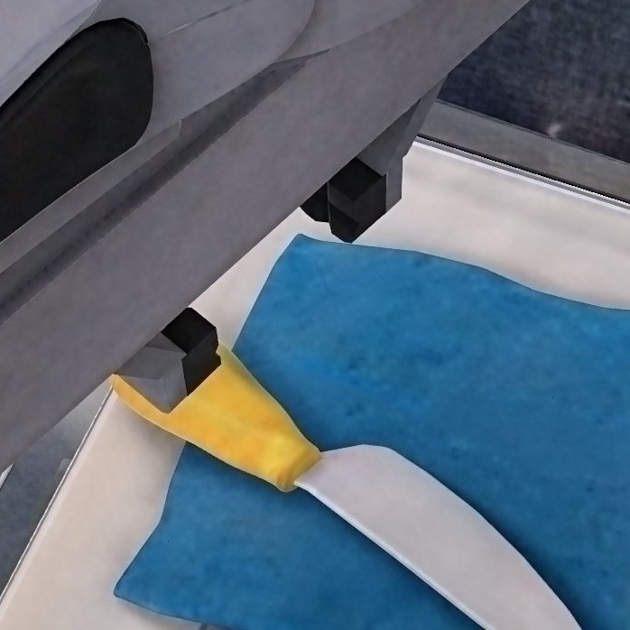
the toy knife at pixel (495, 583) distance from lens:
15 inches
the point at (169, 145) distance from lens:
11 inches
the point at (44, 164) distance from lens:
8 inches
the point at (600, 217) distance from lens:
18 inches
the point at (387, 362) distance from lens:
16 inches
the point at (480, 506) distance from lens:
16 inches
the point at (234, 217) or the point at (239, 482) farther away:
the point at (239, 482)
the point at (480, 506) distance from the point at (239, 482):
2 inches
